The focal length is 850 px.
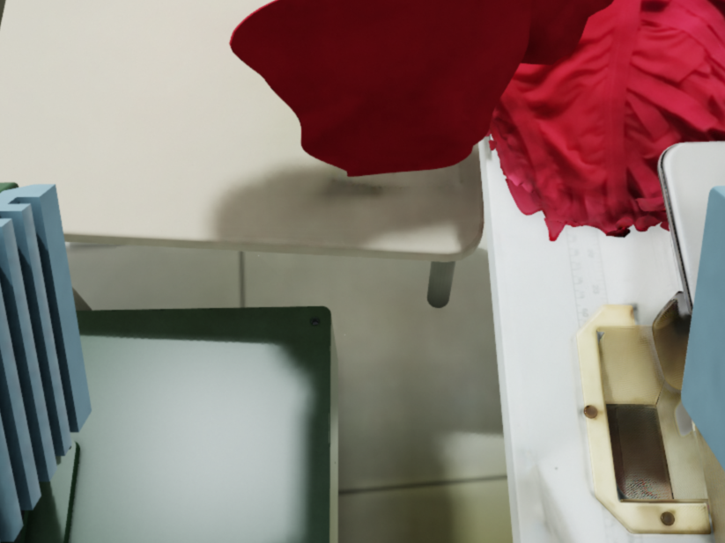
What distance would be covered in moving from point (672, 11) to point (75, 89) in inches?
27.11

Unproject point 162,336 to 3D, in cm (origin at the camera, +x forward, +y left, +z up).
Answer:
(108.8, 25.5, -8.3)

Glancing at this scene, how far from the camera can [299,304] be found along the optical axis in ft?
4.510

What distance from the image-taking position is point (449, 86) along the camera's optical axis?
1.189 ft

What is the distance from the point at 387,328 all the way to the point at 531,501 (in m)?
0.866

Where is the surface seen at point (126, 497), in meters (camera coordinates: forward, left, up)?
(1.005, 0.278, -0.267)

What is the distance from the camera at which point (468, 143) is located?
37.9 cm

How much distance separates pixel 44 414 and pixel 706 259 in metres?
0.061

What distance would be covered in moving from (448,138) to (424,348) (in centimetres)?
98.0

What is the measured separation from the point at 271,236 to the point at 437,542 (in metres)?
0.569

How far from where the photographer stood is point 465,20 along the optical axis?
0.343 m

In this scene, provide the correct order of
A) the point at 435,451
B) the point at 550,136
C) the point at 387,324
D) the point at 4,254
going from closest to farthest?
the point at 4,254 → the point at 550,136 → the point at 435,451 → the point at 387,324

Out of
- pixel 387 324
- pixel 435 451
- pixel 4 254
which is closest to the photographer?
pixel 4 254

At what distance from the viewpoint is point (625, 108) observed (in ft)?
1.692

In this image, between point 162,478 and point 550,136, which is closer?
point 550,136

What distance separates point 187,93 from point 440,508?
2.247 ft

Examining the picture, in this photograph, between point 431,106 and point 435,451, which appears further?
point 435,451

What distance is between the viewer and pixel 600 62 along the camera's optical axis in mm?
515

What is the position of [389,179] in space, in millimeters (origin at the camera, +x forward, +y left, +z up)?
(923, -30, 100)

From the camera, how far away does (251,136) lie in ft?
3.092

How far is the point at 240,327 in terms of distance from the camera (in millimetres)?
1091

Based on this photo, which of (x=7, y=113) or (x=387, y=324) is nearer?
(x=7, y=113)

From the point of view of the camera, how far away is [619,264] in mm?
551
